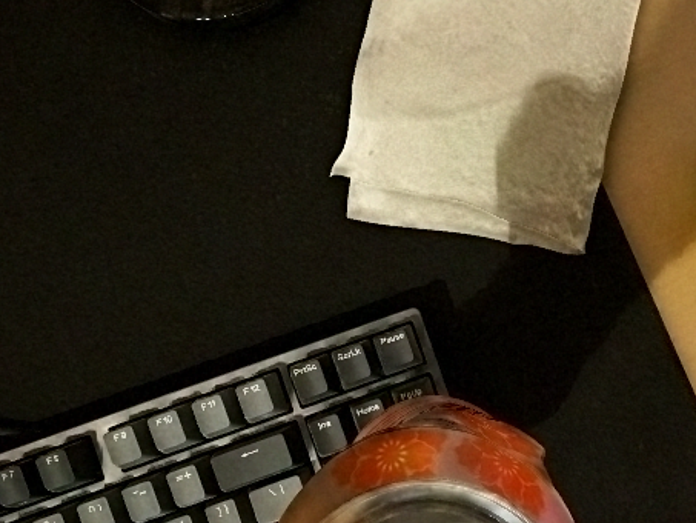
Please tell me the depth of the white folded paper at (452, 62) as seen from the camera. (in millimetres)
about 293 millimeters
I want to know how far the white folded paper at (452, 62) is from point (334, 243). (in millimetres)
about 108 millimeters
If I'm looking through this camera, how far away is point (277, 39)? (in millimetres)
about 314 millimeters
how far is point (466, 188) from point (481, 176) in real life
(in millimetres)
about 10 millimeters
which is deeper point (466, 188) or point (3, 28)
point (3, 28)
